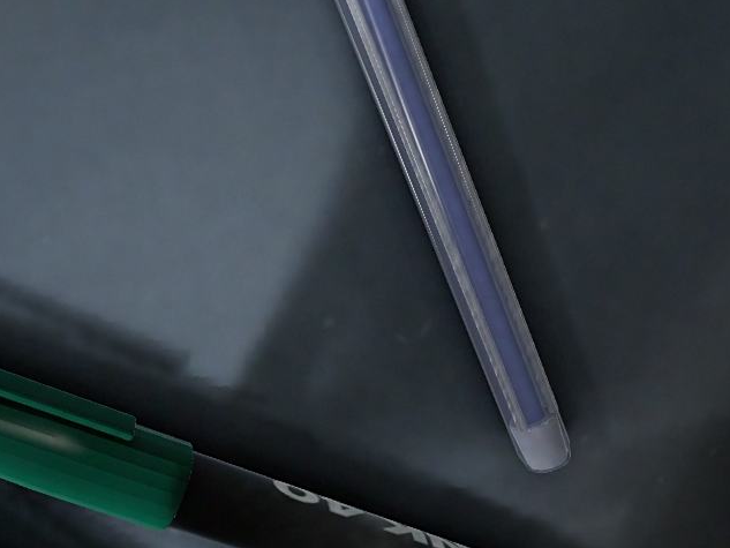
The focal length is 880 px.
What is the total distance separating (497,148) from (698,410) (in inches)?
2.38

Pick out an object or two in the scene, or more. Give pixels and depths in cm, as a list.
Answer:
- blue pen [499, 323]: 14.1 cm

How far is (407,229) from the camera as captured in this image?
0.144 metres

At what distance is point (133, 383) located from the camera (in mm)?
132

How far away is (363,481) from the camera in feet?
0.482

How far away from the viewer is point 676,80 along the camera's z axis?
155 mm

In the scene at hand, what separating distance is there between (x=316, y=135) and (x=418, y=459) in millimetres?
56

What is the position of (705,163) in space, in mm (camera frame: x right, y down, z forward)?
(55, -17, 159)

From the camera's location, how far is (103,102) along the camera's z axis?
4.97 inches

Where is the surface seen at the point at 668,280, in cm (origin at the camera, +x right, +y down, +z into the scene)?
(5.0, 0.2, 16.0)

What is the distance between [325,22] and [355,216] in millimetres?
29

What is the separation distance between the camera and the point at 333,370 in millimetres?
143

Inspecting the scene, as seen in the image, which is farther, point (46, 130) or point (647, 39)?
point (647, 39)

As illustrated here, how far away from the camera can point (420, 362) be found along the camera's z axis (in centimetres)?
14.7

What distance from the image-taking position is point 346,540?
5.25 inches

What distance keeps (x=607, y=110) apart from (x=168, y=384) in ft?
0.270
